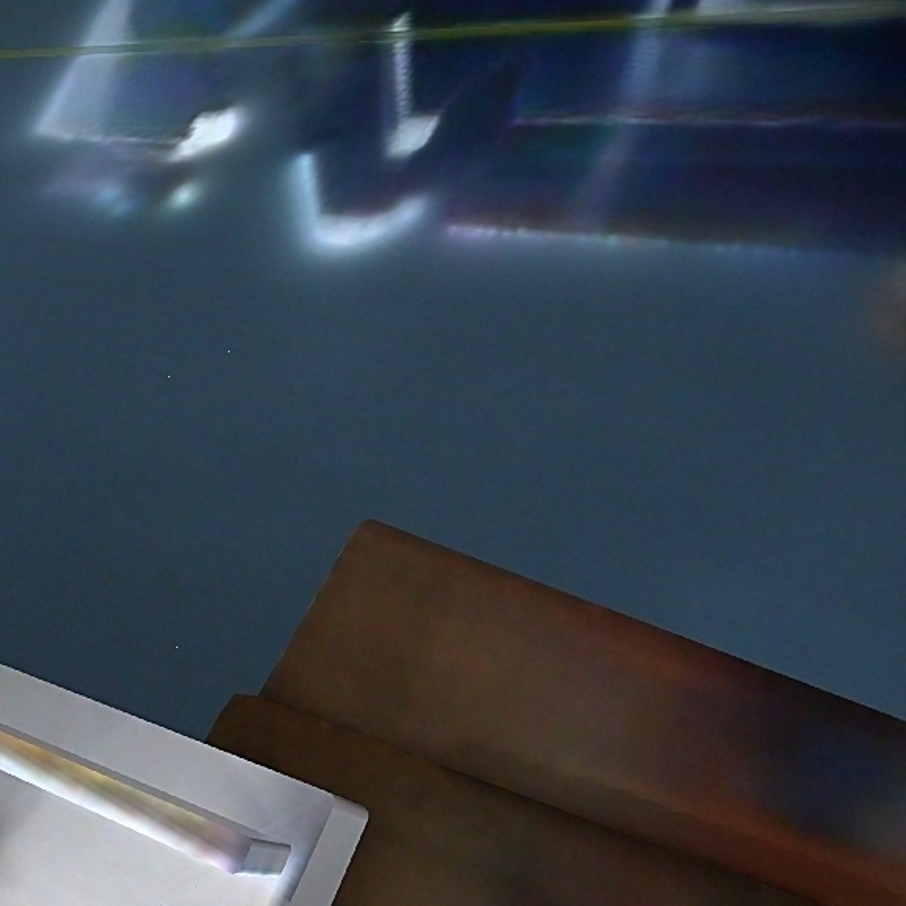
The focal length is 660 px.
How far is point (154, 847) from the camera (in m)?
0.207
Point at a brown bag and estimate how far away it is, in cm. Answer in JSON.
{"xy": [689, 732], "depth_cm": 29.7}
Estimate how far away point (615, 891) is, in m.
0.255
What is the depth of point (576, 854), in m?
0.265
